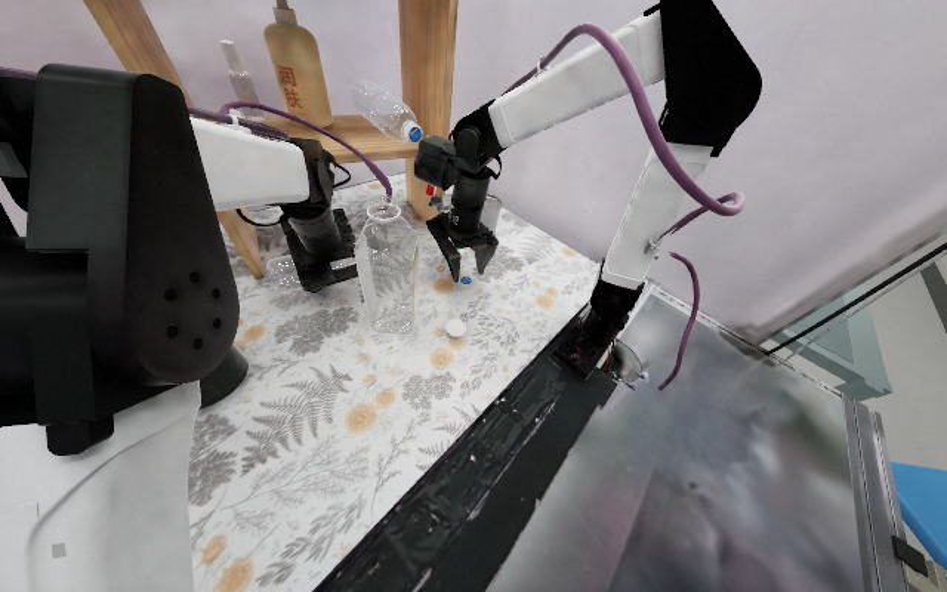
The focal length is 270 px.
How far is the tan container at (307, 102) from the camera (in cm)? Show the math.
True size ~ 7.8 cm
Edges: (276, 81), (322, 67)
Size in pixels = sqrt((322 - 276)**2 + (81 - 67)**2) = 48 px
Depth = focal length * true size / size in pixels = 270 * 7.8 / 48 = 43.9 cm
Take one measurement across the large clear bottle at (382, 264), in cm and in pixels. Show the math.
True size ~ 8.2 cm
Edges: (356, 264), (418, 264)
Size in pixels = 418 - 356 = 62 px
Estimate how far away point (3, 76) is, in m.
0.11
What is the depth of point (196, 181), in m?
0.12
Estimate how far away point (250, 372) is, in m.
0.41
